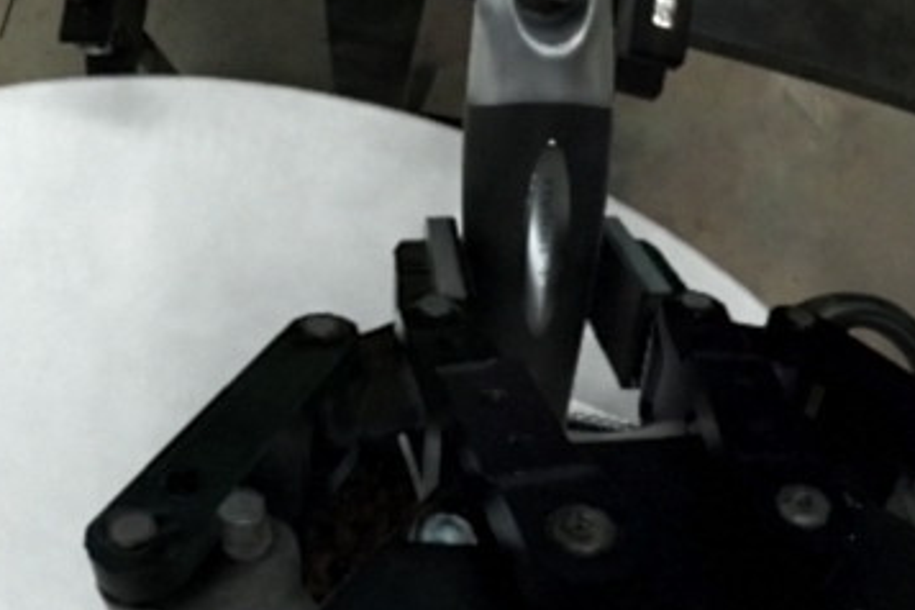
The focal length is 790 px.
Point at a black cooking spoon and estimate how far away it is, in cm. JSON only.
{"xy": [536, 167], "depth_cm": 14.0}
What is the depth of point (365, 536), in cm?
29.0
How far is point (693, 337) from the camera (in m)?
0.12
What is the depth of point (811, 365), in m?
0.11
